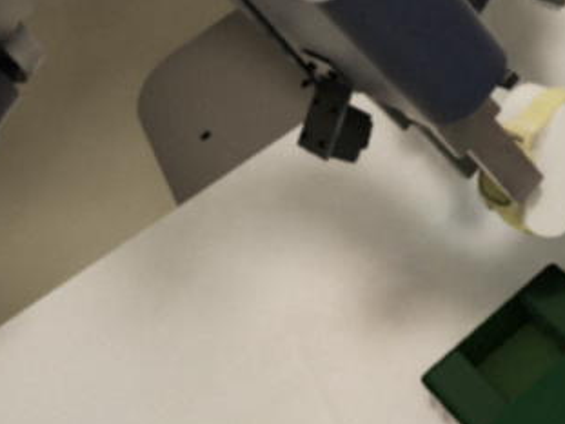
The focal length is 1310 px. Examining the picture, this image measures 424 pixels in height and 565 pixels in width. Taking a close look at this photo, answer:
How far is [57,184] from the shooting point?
2148 millimetres

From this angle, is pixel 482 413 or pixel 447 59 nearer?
pixel 447 59

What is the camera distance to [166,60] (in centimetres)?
157.6

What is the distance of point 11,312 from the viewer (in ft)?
6.682

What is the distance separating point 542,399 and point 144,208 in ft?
4.859

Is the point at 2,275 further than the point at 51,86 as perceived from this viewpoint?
No

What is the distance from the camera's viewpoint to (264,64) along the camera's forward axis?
1.500 meters

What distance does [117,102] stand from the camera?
2.193 meters

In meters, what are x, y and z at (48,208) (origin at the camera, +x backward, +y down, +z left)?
(-2.127, -0.006, 0.379)

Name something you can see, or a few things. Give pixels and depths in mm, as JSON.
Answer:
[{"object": "cream watch", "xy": [553, 100], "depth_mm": 646}]

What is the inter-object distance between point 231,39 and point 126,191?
1.907 ft

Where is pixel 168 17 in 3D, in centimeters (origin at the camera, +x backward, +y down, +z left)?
(-225.4, -33.2, 19.6)

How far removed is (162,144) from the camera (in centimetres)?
150.2

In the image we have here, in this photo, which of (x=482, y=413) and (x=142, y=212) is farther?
(x=142, y=212)

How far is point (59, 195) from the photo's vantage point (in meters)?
2.132

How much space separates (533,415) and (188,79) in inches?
39.70

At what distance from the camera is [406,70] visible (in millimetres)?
518

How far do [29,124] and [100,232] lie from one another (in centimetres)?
31.6
